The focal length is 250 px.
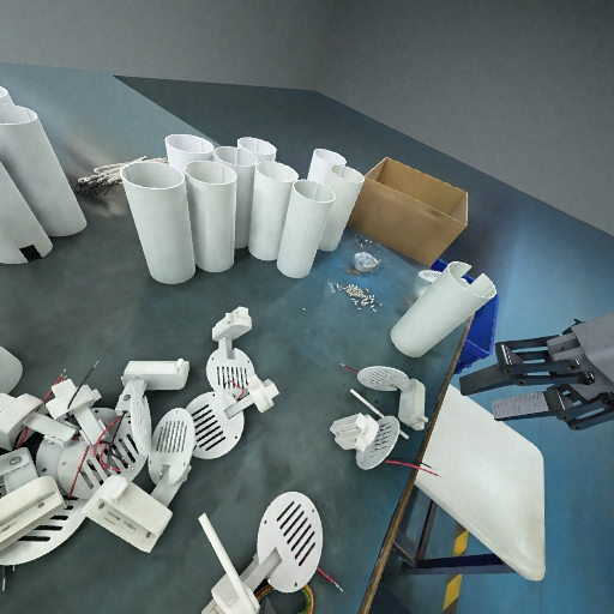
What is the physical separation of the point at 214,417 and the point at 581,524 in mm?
1913

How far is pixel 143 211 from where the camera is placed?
1.229 feet

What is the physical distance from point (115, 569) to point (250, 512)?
136mm

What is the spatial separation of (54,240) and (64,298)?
160 millimetres

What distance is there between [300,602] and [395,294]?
1.862ft

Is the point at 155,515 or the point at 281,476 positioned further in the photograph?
the point at 281,476

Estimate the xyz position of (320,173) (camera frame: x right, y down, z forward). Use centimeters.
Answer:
(3.4, -32.8, 61.0)

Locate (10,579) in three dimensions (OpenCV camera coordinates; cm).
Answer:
(-27.8, 25.6, 23.3)

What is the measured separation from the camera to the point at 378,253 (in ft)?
2.461

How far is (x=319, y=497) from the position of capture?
332mm

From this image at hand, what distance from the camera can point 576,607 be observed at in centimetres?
99.3

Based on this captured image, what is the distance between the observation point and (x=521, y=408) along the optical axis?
0.915 feet

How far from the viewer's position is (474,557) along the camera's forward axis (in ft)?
2.235

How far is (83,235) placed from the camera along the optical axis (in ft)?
1.687

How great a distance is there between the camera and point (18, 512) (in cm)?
22.3

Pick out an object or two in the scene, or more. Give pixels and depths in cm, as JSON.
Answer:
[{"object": "white fixture", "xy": [269, 566], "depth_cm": 26.4}, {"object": "bare fixture", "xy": [136, 519], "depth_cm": 24.3}, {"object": "white cylinder housing", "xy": [173, 248], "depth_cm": 43.4}, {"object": "long white rod", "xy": [241, 590], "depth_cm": 17.6}]

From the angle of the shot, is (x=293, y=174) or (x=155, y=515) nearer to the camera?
(x=155, y=515)

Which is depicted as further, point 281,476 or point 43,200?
point 43,200
